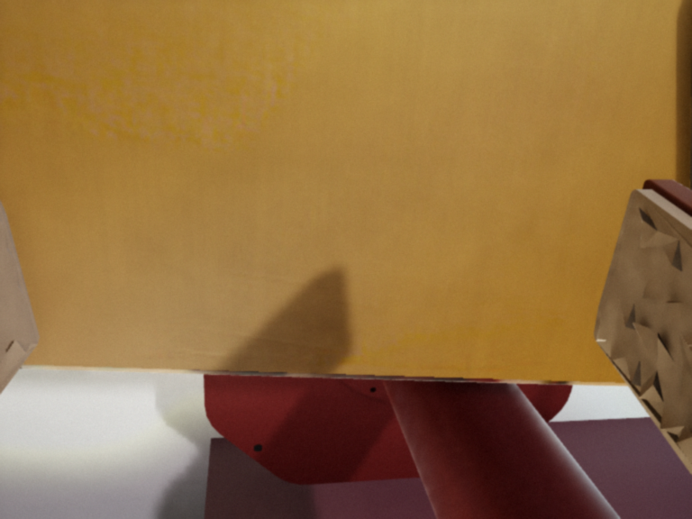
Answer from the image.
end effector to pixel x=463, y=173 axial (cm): 5.1
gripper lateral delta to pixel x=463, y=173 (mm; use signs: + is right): +30
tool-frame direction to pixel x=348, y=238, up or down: down
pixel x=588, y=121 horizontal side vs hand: right
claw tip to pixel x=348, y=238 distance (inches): 2.0
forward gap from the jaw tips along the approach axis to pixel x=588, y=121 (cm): 5.5
